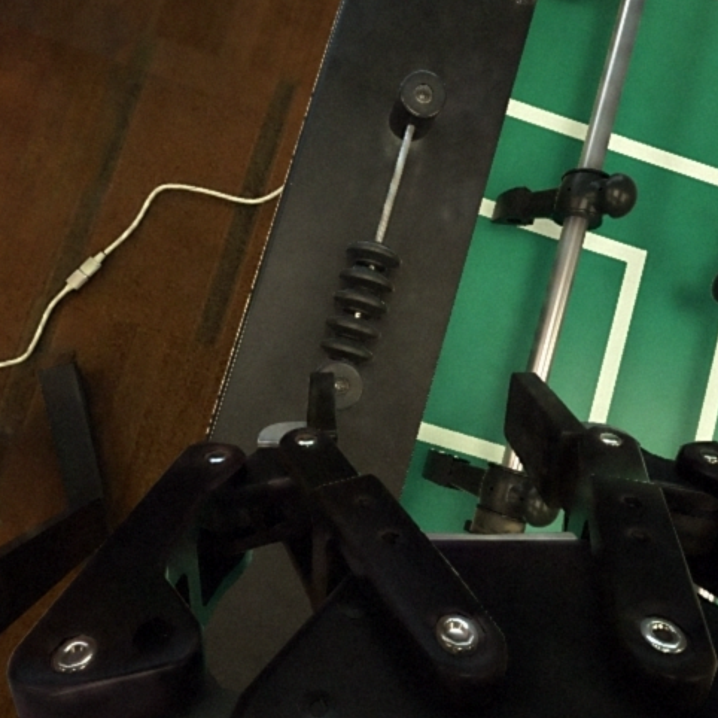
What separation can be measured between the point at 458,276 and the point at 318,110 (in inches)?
5.09

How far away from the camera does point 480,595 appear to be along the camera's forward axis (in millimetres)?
87

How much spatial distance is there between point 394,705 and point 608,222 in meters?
0.483

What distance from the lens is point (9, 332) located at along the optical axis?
108.6cm

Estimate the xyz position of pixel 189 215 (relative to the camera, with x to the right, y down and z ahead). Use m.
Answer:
(-0.356, -0.301, 1.150)

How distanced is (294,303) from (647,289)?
0.320 meters

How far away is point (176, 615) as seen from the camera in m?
0.076

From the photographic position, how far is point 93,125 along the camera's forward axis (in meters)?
1.129

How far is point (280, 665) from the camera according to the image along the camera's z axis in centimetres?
7.3

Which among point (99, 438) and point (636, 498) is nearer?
point (636, 498)

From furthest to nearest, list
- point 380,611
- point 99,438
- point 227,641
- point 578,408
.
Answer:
point 99,438 → point 578,408 → point 227,641 → point 380,611

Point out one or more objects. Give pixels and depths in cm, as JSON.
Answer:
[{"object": "score bead", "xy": [362, 251], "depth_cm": 29.8}, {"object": "white cable", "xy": [88, 265], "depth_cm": 109.5}]

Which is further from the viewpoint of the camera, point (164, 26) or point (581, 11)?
point (164, 26)

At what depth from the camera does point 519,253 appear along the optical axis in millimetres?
466

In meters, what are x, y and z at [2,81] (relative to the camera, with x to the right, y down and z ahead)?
(-0.739, -0.575, 1.105)

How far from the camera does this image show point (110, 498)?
110.0 cm

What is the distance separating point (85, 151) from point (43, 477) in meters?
0.670

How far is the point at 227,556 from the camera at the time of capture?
0.118 m
